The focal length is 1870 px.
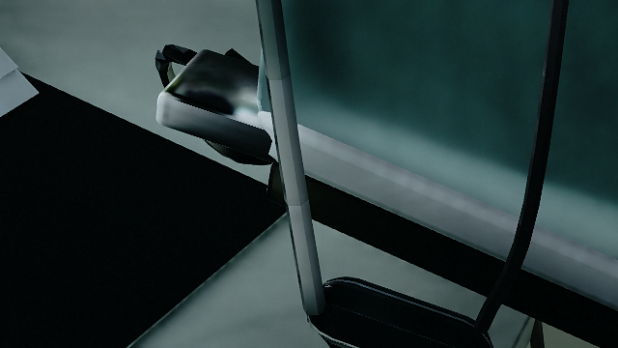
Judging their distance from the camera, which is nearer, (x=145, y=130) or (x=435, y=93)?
(x=435, y=93)

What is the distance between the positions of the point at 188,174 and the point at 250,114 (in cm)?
21.0

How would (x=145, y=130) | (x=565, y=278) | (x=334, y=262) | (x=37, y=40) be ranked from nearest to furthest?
(x=565, y=278) < (x=334, y=262) < (x=145, y=130) < (x=37, y=40)

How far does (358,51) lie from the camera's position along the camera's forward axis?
51.4cm

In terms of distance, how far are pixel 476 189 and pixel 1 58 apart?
32.3cm

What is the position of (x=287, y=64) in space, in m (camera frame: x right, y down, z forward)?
(-0.005, -0.026, 0.436)

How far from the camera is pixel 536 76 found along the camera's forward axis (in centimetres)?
48.7

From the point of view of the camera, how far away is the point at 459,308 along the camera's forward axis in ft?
2.333

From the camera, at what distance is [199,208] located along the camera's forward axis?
2.411ft

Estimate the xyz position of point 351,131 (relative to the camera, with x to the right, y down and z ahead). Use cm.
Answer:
(1.2, -1.2, 53.1)

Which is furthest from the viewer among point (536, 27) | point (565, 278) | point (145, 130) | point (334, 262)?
point (145, 130)

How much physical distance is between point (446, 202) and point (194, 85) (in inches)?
3.45

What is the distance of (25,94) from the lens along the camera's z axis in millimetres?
781

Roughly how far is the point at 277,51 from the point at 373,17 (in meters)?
0.079

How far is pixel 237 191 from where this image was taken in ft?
2.456

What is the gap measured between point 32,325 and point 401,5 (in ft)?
0.734

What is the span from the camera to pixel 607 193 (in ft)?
1.621

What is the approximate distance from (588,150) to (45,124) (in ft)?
1.090

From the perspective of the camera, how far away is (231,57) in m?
0.574

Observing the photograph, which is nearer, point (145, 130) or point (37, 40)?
point (145, 130)

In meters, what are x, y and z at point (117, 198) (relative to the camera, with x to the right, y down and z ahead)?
(-0.075, 0.010, 0.732)

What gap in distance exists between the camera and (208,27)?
0.863m

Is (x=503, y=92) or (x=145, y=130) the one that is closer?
(x=503, y=92)
